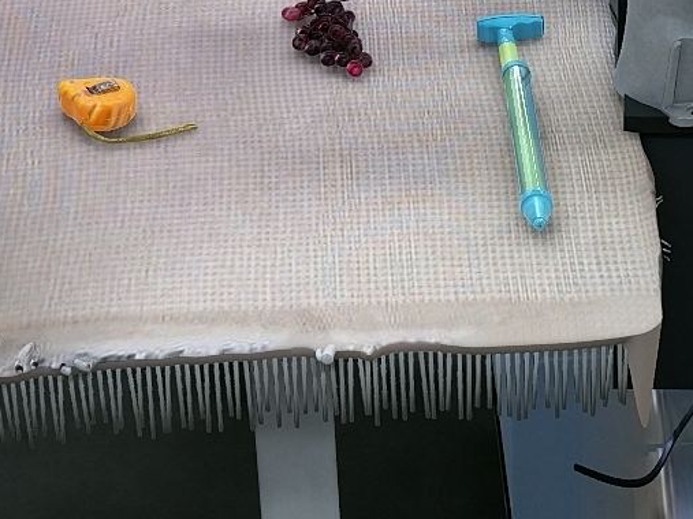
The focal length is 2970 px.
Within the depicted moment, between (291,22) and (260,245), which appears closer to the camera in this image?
(260,245)

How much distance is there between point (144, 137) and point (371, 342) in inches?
17.27

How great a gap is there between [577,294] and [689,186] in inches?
13.35

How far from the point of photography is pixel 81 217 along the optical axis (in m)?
2.92

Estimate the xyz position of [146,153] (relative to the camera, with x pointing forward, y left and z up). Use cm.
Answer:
(301.4, 20.3, 10.8)

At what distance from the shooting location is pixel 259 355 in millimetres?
2724

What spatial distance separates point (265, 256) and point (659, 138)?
17.83 inches

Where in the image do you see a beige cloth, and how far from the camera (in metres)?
(332, 228), 2.879 metres

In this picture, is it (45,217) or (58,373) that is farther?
(45,217)

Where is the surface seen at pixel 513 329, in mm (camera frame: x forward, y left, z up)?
(2722, -153, -65)

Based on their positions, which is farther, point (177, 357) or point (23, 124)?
point (23, 124)

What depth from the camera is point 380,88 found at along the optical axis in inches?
122.19

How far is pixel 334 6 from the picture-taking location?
3193 millimetres

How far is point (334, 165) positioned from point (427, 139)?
0.10 meters

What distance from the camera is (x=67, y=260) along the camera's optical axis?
285.4 centimetres

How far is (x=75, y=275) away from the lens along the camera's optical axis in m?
2.83

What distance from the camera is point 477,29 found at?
316.4cm

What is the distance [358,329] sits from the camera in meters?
2.73
